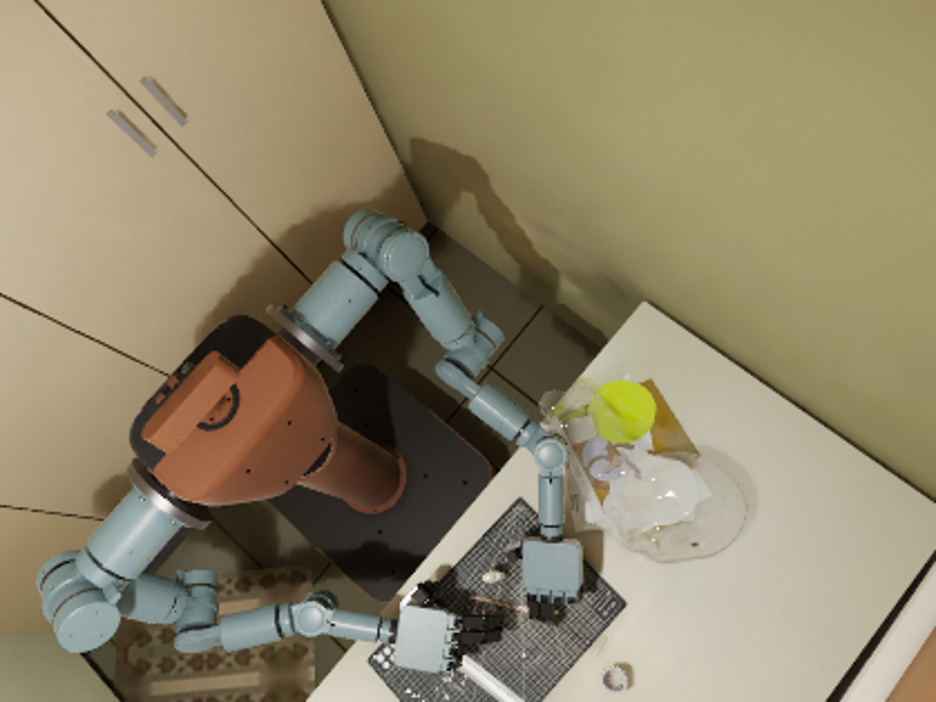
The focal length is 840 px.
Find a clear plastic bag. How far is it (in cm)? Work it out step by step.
Pixel: (682, 484)
Opposite edges: (574, 387), (712, 555)
Apparent size = sqrt((712 - 574)^2 + (555 - 387)^2) = 217 px
Real size ≈ 43.2 cm
Distance = focal length * real size / apparent size = 840 * 43.2 / 217 = 167.2 cm
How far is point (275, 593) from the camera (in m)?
2.478
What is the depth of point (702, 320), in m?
1.744
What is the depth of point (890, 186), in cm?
94.7
